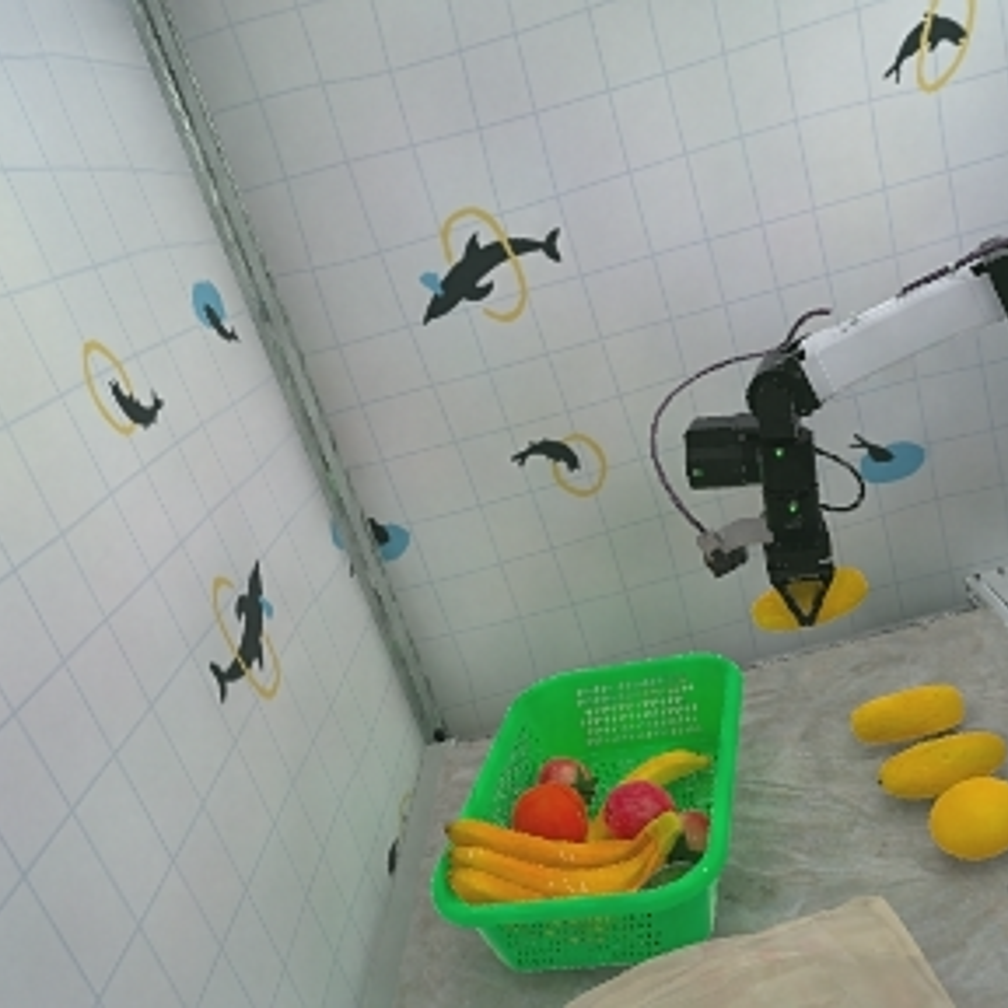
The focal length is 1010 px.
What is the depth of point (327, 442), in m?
1.19
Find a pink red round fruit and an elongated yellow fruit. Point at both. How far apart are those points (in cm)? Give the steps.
Pink red round fruit: at (628, 796), depth ≈ 96.6 cm
Elongated yellow fruit: at (922, 701), depth ≈ 101.9 cm
Difference in the image plane ≈ 30.9 cm
Depth difference = 101.9 - 96.6 = 5.3 cm
Total distance = √(difference in the image plane² + depth difference²) = √(30.9² + 5.3²) = 31.4 cm
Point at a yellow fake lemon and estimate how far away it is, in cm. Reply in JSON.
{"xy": [978, 824], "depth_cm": 84.2}
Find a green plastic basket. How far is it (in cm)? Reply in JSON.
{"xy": [547, 712], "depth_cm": 115.1}
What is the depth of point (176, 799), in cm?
73.3
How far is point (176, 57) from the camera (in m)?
1.05
